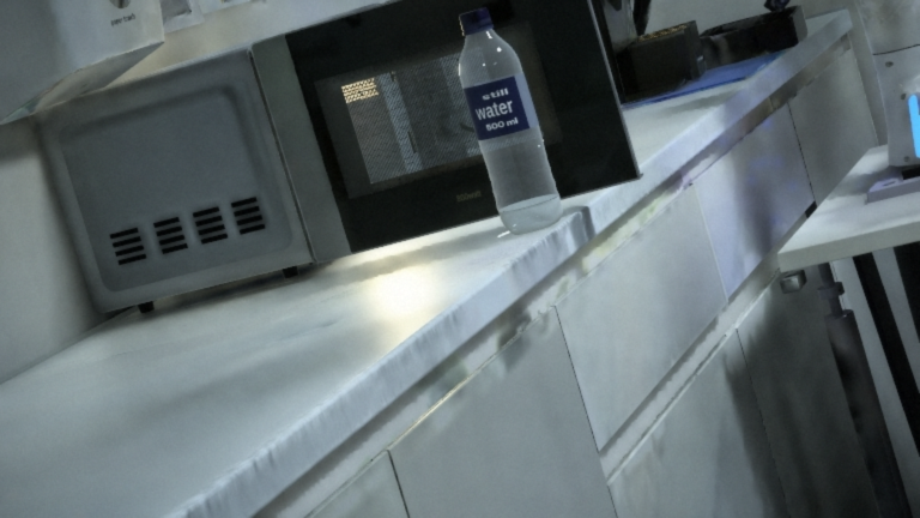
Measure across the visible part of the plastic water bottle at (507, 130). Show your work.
Physical span ≈ 6.3 cm
Endpoints: (476, 138), (538, 123)
Span in the image = √((538 − 476)² + (138 − 123)²) = 64 px
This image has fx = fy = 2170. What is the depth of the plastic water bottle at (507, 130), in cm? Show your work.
Distance from the camera = focal length × physical span ÷ span in the image = 2170 × 6.3 ÷ 64 = 213.6 cm
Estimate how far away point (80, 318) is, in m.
2.38
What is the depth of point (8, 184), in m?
2.31
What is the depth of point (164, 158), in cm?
232.8
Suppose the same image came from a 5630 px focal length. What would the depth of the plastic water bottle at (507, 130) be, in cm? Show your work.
Distance from the camera = focal length × physical span ÷ span in the image = 5630 × 6.3 ÷ 64 = 554.2 cm
